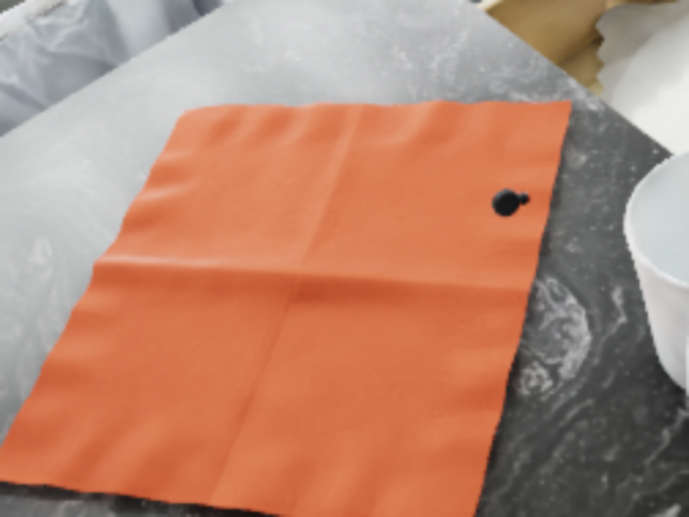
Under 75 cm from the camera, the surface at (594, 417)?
yep
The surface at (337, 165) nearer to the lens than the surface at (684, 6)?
yep
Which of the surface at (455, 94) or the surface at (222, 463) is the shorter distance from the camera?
the surface at (222, 463)
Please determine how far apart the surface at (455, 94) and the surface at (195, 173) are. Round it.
approx. 15 cm
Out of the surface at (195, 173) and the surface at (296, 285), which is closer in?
the surface at (296, 285)
